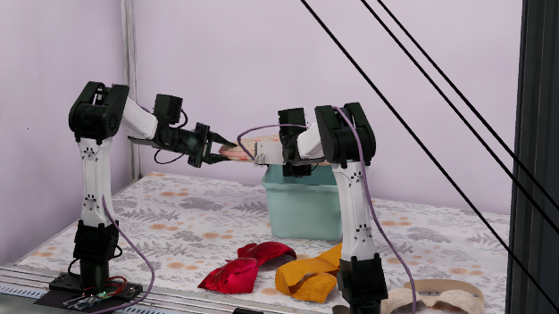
Measured from the camera, the spot at (x=414, y=253) is 10 feet away.
The direct distance between the orange bra seen at (x=327, y=277) and the spot at (x=218, y=89) works out to 3 feet.
The estimated depth of the orange bra seen at (x=327, y=277) from the camera is 9 feet.
From the lens, the beige bra seen at (x=466, y=301) is about 8 feet away.
From where the picture was taken, the red bra seen at (x=221, y=280) is about 9 feet away.
From the lens, the spot at (x=136, y=105) is about 9 feet away.
